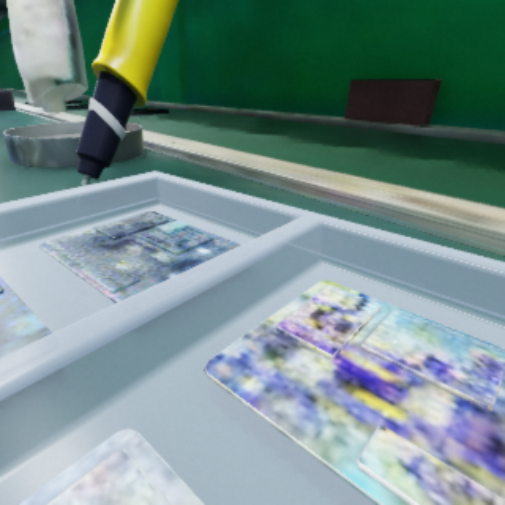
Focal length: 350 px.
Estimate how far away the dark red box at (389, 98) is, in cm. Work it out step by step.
True size ~ 13.3 cm
Endpoints: (349, 95), (435, 102)
Size in pixels = sqrt((435 - 349)**2 + (102 - 95)**2) = 86 px
Distance = focal length * true size / size in pixels = 350 * 13.3 / 86 = 54.1 cm
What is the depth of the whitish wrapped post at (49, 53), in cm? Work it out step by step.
True size ~ 13.4 cm
Endpoints: (15, 60), (83, 48)
Size in pixels = sqrt((83 - 15)**2 + (60 - 48)**2) = 69 px
Distance = focal length * true size / size in pixels = 350 * 13.4 / 69 = 68.0 cm
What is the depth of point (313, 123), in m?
0.645
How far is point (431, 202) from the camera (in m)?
0.197
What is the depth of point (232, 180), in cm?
26.3
